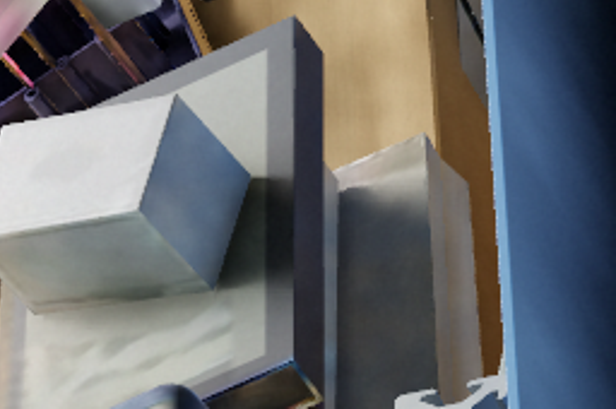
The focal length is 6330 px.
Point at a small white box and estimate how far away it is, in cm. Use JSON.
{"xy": [119, 179], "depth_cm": 301.1}
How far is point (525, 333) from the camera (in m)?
2.29
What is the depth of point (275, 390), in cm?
295.9
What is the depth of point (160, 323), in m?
3.02
